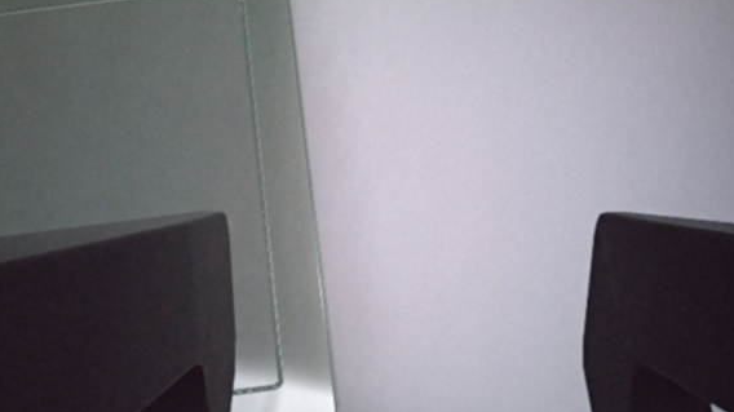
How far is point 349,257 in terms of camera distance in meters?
0.26

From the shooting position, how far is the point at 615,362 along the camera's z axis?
2.88 inches

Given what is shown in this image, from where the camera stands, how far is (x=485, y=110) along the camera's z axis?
0.26 metres

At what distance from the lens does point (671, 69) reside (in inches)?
10.35

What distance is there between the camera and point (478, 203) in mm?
258

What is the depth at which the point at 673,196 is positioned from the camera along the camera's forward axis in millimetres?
258

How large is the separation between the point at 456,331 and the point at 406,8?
0.288ft

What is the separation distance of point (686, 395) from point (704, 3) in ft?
0.72

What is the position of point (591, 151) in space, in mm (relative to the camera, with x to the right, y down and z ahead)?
(60, -14, 260)

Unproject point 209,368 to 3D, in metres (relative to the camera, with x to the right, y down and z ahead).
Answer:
(-0.011, 0.012, 0.071)

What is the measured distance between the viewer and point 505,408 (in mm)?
251

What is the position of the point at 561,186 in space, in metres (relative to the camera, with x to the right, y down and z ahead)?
(0.051, -0.005, 0.259)

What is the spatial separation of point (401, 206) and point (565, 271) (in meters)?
0.05

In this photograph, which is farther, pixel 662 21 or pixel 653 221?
pixel 662 21

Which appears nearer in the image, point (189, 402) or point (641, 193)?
point (189, 402)

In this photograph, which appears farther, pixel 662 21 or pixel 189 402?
pixel 662 21

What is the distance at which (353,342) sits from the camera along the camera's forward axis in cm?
25.4

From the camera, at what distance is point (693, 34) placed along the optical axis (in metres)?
0.26

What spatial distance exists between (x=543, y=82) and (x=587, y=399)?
8.5 cm

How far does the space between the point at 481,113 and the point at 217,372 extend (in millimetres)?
195

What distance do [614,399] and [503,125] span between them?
19.2cm
